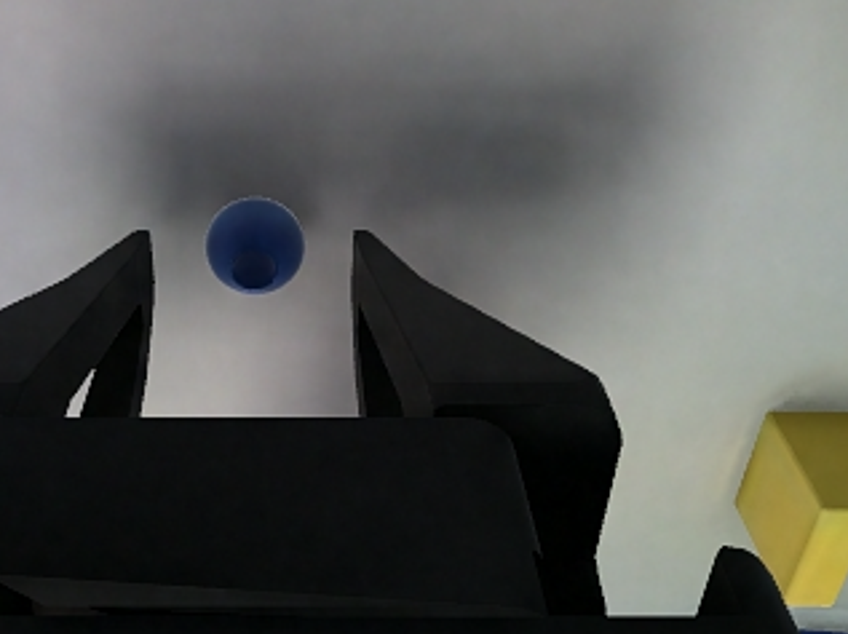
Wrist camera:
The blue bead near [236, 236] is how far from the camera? The camera is 7.1 inches from the blue bead near [236, 236].
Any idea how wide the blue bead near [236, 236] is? Probably around 0.7 inches.
